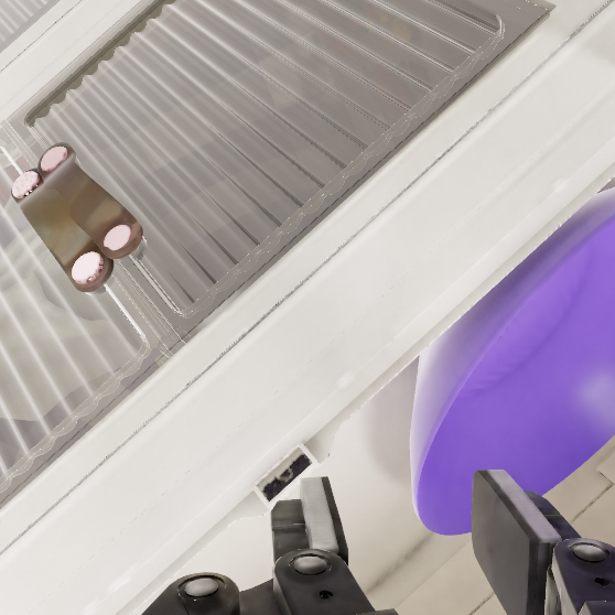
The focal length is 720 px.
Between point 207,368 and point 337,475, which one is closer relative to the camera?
point 207,368

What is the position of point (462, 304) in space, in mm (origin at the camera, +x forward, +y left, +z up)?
(252, -54, 1)

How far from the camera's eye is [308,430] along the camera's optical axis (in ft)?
0.798

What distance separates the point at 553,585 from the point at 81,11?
16.10 inches

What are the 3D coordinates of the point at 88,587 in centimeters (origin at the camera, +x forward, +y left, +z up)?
(23.6, 7.4, -9.5)

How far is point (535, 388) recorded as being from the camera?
39.6 centimetres

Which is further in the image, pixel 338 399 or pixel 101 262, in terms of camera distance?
pixel 101 262

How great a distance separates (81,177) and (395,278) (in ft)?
0.509

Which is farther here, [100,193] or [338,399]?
[100,193]

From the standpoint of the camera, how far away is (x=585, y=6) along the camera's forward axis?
0.926 feet

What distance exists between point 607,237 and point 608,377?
0.289ft

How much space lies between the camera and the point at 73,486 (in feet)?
0.854

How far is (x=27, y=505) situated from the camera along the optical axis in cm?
26.4

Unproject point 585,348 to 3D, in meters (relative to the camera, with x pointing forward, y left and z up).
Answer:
(0.394, -0.152, -0.023)

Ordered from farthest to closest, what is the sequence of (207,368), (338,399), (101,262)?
(101,262) → (207,368) → (338,399)

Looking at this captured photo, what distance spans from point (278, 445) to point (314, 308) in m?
0.052

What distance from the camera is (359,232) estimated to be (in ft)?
0.886

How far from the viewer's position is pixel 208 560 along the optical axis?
0.333m

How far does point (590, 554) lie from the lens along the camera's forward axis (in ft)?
0.397

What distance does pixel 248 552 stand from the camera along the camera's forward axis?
1.154 ft

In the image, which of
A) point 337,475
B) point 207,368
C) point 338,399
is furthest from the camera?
point 337,475

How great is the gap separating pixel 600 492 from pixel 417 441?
0.788 ft

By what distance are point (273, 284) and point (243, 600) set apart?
0.166 meters
